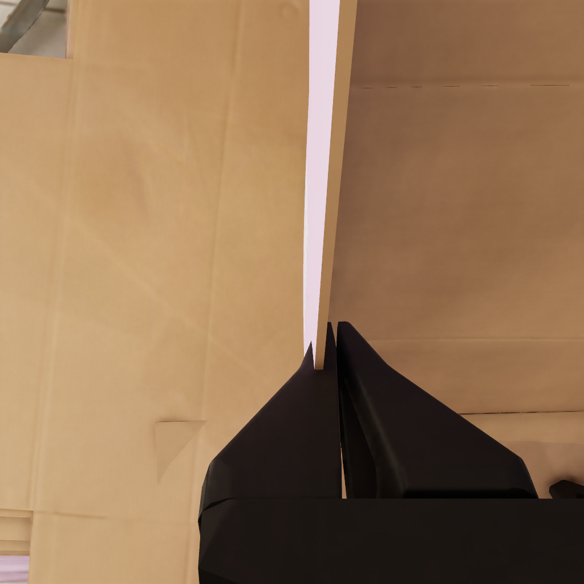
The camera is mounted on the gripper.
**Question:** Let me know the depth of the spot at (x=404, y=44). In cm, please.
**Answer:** The depth of the spot at (x=404, y=44) is 17.0 cm.

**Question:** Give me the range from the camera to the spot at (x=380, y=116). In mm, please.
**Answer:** Looking through the camera, the spot at (x=380, y=116) is about 191 mm away.

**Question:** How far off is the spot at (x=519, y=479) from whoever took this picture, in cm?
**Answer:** The spot at (x=519, y=479) is at a depth of 8.3 cm.

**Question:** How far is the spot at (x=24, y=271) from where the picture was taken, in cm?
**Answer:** From where the picture was taken, the spot at (x=24, y=271) is about 38.5 cm away.

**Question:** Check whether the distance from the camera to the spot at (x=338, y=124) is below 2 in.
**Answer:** no

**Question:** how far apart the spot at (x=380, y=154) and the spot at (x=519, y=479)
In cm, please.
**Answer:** The distance from the spot at (x=380, y=154) to the spot at (x=519, y=479) is 14.2 cm.

